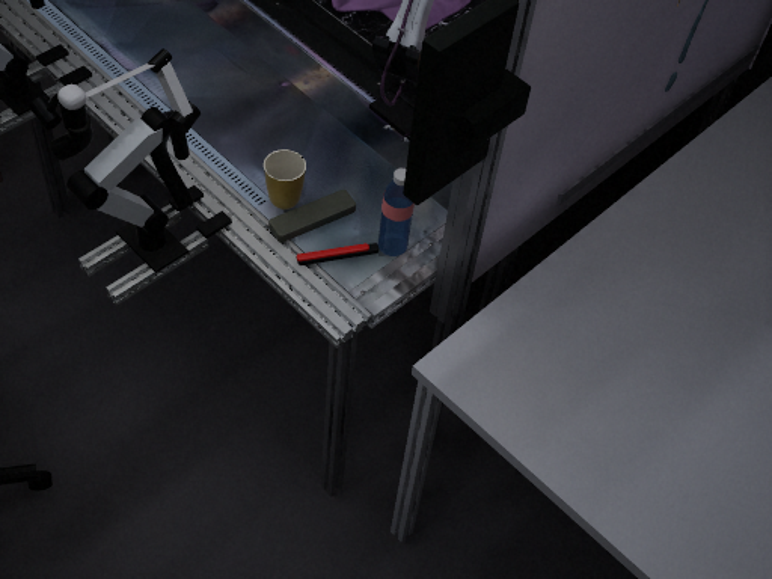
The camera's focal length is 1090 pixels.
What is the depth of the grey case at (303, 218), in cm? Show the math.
Actual size ≈ 18.3 cm
Endpoints: (271, 232), (352, 198)
Size in the image = √((352 − 271)² + (232 − 198)²) = 88 px
Depth = focal length × actual size / size in the image = 1090 × 18.3 / 88 = 226.7 cm
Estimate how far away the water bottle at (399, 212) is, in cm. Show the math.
Actual size ≈ 6.1 cm
Endpoints: (381, 210), (412, 214)
Size in the image = √((412 − 381)² + (214 − 210)²) = 31 px
Depth = focal length × actual size / size in the image = 1090 × 6.1 / 31 = 214.5 cm
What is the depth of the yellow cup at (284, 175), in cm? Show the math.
Actual size ≈ 12.0 cm
Endpoints: (284, 149), (284, 209)
Size in the image = 209 − 149 = 60 px
Depth = focal length × actual size / size in the image = 1090 × 12.0 / 60 = 218.0 cm
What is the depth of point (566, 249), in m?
2.22
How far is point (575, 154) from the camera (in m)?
2.24
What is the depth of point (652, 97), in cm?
235.3
